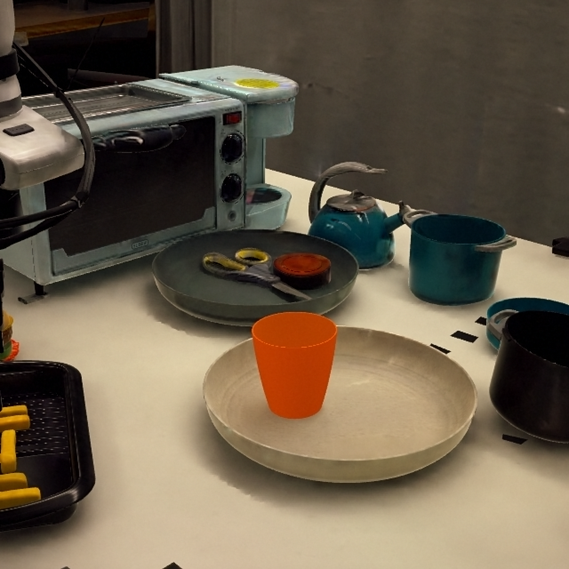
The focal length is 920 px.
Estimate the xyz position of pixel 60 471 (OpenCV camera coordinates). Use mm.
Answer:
(-187, 157, 775)

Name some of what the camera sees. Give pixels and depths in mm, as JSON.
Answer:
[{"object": "orange cup", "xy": [306, 365], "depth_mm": 816}, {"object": "teal kettle", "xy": [331, 226], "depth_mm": 1206}, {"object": "teal pot", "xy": [440, 261], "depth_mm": 1087}, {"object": "beige plate", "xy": [373, 427], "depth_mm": 840}, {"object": "red round container", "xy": [300, 264], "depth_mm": 1152}]

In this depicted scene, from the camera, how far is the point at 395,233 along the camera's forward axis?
1.340 m

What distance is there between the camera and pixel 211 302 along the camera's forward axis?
1.014 metres

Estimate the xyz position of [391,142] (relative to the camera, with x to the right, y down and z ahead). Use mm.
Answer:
(207, -274, 1786)

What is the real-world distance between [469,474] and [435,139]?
1.033 meters

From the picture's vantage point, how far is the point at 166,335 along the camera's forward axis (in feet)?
3.345

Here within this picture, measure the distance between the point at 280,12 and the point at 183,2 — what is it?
0.282m

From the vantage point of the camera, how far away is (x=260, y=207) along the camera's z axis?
130.8 centimetres

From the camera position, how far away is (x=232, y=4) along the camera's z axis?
1.969 metres

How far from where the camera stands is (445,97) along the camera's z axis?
66.10 inches

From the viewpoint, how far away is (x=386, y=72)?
5.758 ft

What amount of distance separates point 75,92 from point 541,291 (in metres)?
0.653

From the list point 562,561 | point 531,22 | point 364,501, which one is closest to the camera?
point 562,561

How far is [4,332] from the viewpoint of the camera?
929 millimetres

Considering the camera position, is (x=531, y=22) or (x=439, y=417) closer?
(x=439, y=417)

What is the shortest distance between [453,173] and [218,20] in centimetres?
64.7

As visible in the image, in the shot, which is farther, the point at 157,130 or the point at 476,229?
the point at 476,229
